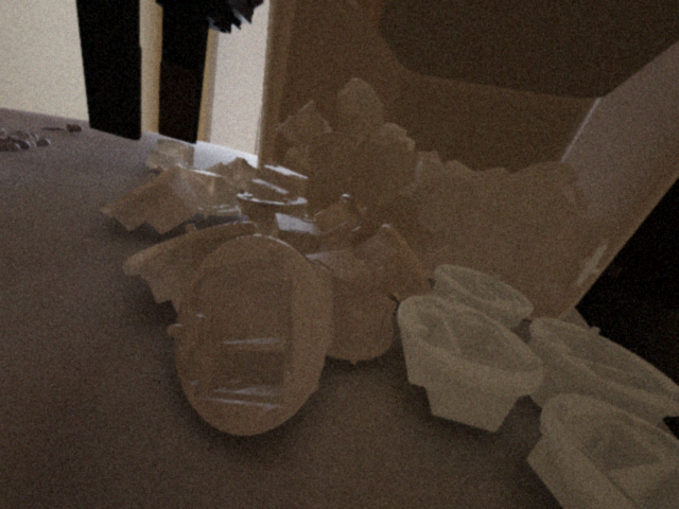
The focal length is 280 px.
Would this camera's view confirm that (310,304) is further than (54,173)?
No

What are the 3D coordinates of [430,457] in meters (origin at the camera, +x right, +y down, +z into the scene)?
(0.016, 0.036, 0.050)

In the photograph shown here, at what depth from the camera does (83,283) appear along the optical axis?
0.225 ft

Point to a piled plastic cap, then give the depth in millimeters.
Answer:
(451,365), 49 millimeters

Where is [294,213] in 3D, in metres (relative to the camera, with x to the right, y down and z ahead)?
(-0.020, -0.018, 0.123)

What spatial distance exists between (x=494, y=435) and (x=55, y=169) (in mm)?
202

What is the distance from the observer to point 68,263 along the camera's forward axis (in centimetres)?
7.4

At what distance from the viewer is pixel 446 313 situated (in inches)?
2.71

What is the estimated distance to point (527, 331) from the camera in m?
0.108

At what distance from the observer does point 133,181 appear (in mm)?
150

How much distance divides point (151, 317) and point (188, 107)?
182 mm

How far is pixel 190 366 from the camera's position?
0.048 m

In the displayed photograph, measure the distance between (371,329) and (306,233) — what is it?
0.035m

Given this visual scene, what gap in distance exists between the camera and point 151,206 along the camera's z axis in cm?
9.4

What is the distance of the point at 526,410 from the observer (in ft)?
0.222

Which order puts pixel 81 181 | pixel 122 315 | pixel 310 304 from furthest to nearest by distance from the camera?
pixel 81 181 → pixel 122 315 → pixel 310 304

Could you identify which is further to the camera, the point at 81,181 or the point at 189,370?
the point at 81,181

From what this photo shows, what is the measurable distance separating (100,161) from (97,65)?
51 millimetres
